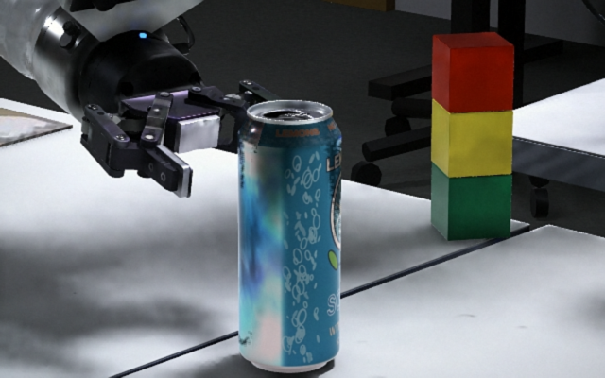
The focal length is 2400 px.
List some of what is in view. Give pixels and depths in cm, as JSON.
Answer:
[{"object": "red cube", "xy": [475, 71], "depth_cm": 178.0}, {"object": "blue can", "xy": [304, 163], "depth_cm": 149.2}, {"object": "cardboard sheet", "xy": [16, 122], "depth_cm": 214.4}, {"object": "green cube", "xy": [476, 196], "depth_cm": 180.7}, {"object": "yellow cube", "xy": [466, 136], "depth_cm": 179.2}]

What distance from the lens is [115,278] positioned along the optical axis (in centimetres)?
172.5

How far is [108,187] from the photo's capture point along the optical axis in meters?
1.953

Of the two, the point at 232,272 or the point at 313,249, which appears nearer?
the point at 313,249

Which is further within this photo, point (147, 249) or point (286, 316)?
point (147, 249)

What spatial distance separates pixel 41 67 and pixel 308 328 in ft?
1.000

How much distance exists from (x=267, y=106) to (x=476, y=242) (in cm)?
32.9

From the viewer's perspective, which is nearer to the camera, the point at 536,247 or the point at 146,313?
the point at 146,313

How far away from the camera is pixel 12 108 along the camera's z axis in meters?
2.208

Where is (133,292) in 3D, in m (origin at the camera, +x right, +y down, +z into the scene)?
(-0.119, 0.073, 1.694)

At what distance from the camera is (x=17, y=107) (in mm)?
2211

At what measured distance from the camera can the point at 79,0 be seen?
1.609 meters

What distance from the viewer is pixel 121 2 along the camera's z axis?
1.636 m

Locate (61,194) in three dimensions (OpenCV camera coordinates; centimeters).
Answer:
(-19.4, 0.4, 193.4)

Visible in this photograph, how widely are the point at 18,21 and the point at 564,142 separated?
1.762ft

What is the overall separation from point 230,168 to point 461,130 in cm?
28.5

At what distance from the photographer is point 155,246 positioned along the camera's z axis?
180.0 centimetres

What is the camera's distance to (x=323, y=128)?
149.9cm
